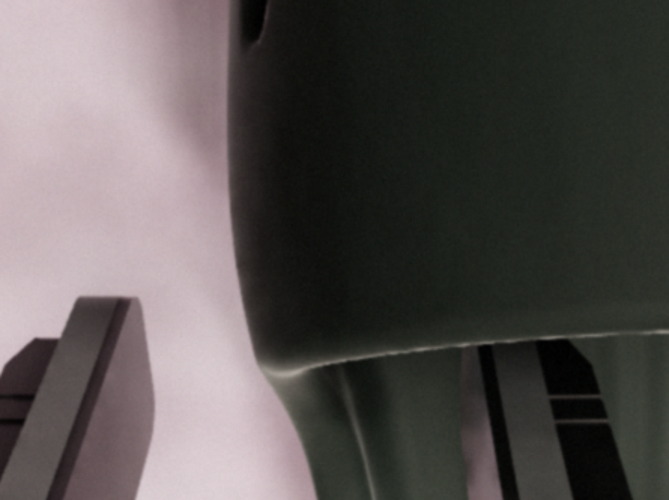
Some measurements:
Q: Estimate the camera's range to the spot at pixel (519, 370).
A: approx. 11.7 cm
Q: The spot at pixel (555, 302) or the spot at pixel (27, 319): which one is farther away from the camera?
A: the spot at pixel (27, 319)
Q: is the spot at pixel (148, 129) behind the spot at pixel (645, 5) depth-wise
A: yes
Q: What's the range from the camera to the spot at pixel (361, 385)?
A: approx. 15.3 cm
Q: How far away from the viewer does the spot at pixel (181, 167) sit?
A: approx. 15.9 cm
